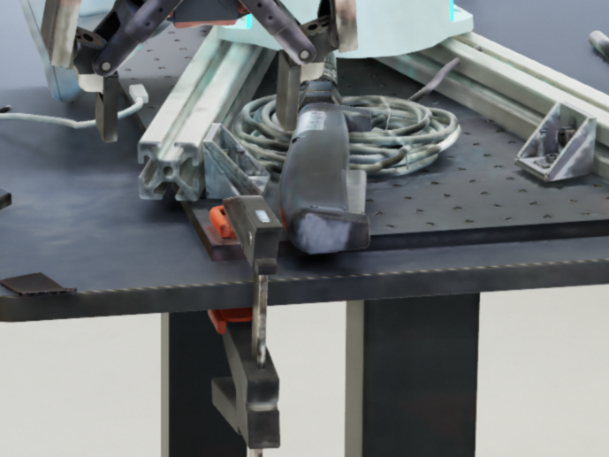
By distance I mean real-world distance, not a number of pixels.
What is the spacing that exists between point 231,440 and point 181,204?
93.5 cm

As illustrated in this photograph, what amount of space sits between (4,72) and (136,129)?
174 millimetres

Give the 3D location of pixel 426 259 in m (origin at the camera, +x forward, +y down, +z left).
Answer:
(1.462, 0.019, -0.074)

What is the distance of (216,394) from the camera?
152.2 centimetres

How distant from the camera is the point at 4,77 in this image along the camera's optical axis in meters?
1.808

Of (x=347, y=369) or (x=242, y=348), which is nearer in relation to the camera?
(x=242, y=348)

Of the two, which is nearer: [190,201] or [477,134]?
[190,201]

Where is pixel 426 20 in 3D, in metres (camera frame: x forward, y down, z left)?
(1.700, -0.146, -0.086)

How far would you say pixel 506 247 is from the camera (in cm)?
148.3

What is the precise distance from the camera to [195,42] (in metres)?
1.888

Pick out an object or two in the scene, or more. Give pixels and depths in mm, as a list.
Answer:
- coiled gray cable (392, 159): 1553 mm

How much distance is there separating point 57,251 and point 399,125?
292 millimetres

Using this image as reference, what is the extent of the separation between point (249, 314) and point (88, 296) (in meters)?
0.122

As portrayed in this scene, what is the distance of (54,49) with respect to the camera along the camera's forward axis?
1152 mm

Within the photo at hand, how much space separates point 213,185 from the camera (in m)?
1.516

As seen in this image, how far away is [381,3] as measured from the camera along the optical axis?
5.490 feet

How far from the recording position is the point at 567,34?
195.3 cm
